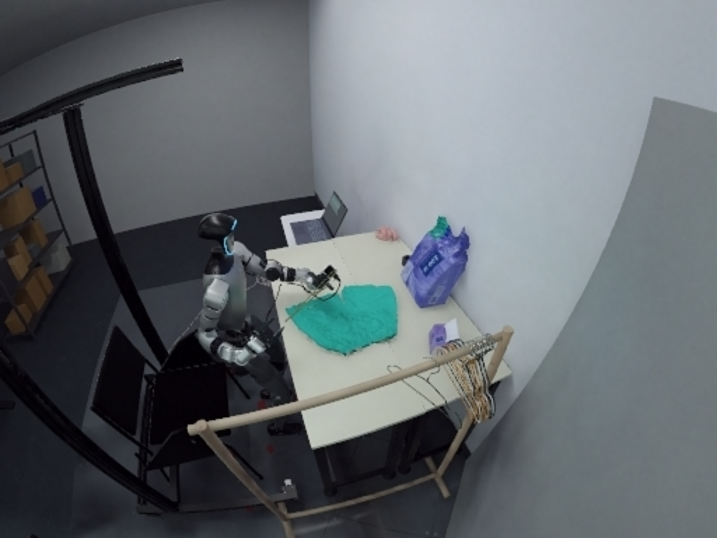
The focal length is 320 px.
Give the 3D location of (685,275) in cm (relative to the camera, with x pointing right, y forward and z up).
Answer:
(50.2, 31.5, -1.0)

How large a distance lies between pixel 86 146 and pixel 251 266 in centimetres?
95.4

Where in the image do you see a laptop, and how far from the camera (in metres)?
(338, 212), 2.248 metres

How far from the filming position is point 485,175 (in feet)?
3.57

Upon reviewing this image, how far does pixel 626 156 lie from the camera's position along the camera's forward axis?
542 millimetres

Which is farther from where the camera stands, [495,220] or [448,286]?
[448,286]

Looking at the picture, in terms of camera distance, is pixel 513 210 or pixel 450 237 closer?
pixel 513 210

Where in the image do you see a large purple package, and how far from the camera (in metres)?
(434, 258), 1.360 metres

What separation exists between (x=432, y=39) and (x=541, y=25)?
629 millimetres

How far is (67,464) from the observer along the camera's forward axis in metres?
1.20

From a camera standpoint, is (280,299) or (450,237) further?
(280,299)

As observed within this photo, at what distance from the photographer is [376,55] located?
1.70 meters

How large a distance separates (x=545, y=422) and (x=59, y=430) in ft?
4.70

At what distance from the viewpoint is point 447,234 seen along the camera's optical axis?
1.37 m

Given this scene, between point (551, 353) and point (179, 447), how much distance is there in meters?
1.46

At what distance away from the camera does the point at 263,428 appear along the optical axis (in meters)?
1.68

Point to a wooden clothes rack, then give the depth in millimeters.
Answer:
(210, 436), 602 millimeters

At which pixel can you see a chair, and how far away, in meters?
(175,385), 1.373 meters

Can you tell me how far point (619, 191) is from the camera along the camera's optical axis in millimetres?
587

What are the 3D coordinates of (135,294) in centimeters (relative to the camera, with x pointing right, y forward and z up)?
(-116.9, 141.2, -13.6)

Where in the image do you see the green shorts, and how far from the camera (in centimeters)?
(350, 324), 132.1 centimeters

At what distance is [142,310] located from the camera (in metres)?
1.47
